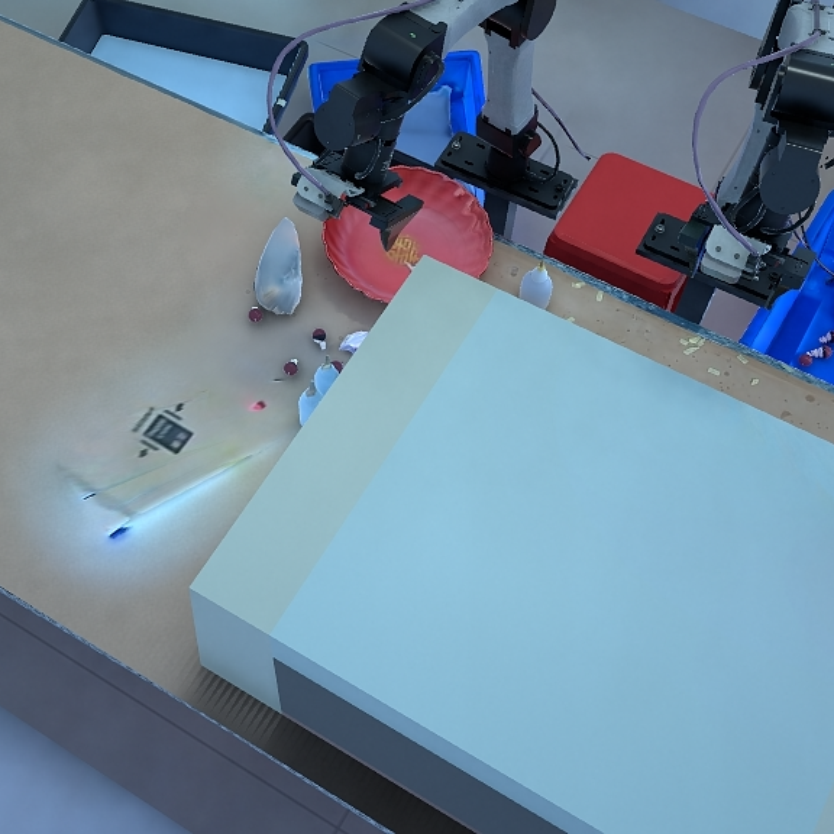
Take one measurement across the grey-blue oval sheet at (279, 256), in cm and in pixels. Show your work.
Actual size ≈ 14.2 cm
Endpoints: (274, 312), (284, 218)
Apparent size = √((284 - 274)² + (312 - 218)²) = 95 px
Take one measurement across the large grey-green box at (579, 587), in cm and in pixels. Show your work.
Actual size ≈ 56.6 cm
Endpoints: (469, 829), (678, 372)
Apparent size = √((678 - 469)² + (829 - 372)²) = 503 px
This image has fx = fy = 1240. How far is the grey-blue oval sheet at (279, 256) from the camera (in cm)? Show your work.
Depth = focal length · actual size / apparent size = 1240 · 14.2 / 95 = 185.3 cm
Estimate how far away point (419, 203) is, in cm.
153.1
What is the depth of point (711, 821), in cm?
116.7
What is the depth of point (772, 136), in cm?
130.0
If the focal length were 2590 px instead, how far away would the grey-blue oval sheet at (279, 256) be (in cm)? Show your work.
Depth = focal length · actual size / apparent size = 2590 · 14.2 / 95 = 387.1 cm
